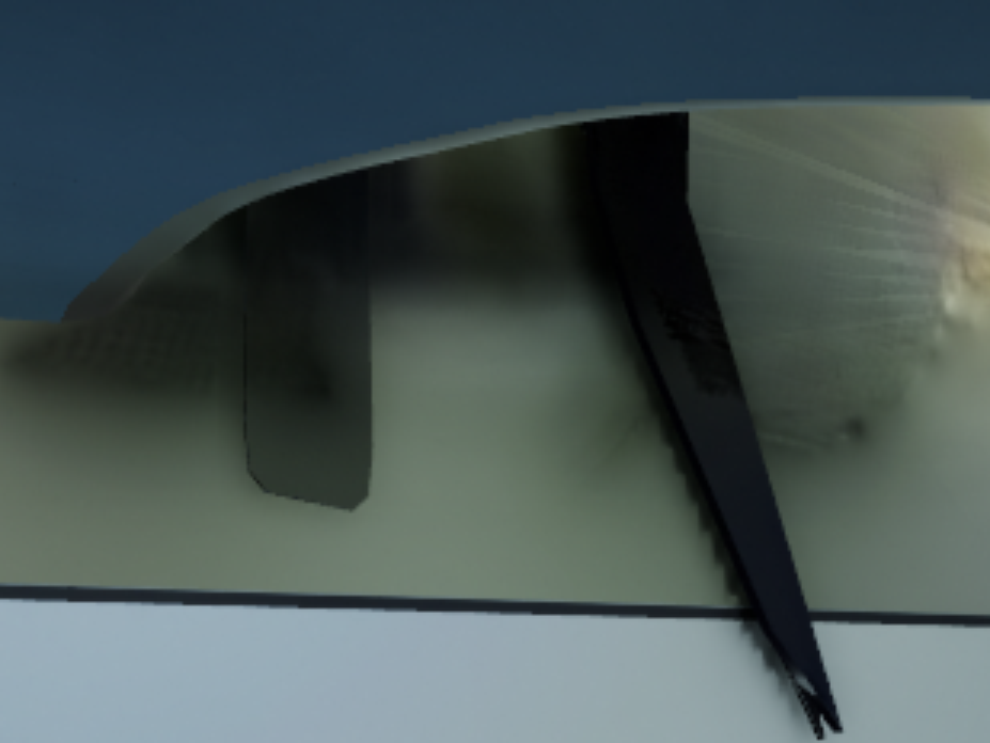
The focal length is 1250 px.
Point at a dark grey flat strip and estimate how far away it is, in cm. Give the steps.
Location: (328, 248)
Edges: (244, 339), (371, 339)
Size in pixels = 371 - 244 = 127 px
Real size ≈ 2.8 cm
Depth = focal length × real size / size in pixels = 1250 × 2.8 / 127 = 27.6 cm
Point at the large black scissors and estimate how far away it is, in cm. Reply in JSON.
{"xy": [642, 248], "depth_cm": 29.3}
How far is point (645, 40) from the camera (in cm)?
14.7
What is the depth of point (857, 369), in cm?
31.9
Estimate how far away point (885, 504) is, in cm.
31.3
